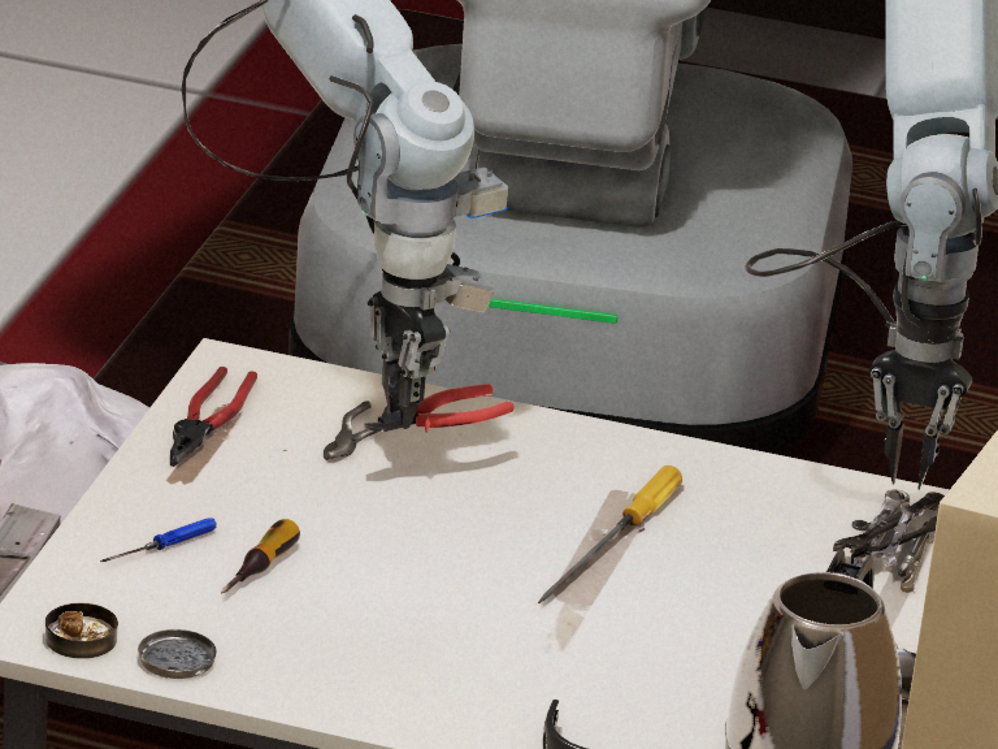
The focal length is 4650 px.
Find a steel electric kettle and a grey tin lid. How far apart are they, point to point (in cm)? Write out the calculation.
Steel electric kettle: at (805, 637), depth ≈ 395.7 cm
Grey tin lid: at (161, 645), depth ≈ 417.7 cm
Offset across the image ≈ 55.6 cm
Depth offset = 417.7 − 395.7 = 22.0 cm
Straight-line distance = √(offset across the image² + depth offset²) = √(55.6² + 22.0²) = 59.8 cm
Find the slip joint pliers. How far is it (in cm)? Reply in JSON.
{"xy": [345, 447], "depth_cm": 449.0}
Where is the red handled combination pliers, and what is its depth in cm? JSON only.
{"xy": [186, 440], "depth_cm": 449.2}
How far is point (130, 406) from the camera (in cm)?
489.6
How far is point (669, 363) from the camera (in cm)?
492.6
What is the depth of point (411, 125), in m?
4.239
